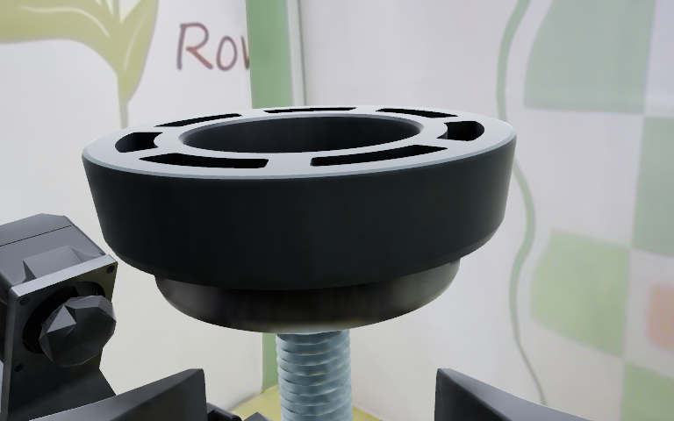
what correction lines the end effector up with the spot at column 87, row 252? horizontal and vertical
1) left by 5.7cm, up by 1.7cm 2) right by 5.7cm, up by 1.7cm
1)
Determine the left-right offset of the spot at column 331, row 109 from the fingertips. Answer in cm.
right by 0.2cm
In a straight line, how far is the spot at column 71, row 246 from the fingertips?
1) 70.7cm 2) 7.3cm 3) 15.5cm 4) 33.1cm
2)
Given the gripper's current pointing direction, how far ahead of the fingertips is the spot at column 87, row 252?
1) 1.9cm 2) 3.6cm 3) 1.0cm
2)
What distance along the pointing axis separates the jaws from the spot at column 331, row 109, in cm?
1.0cm
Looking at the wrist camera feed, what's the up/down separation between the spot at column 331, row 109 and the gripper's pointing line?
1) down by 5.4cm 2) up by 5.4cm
2)
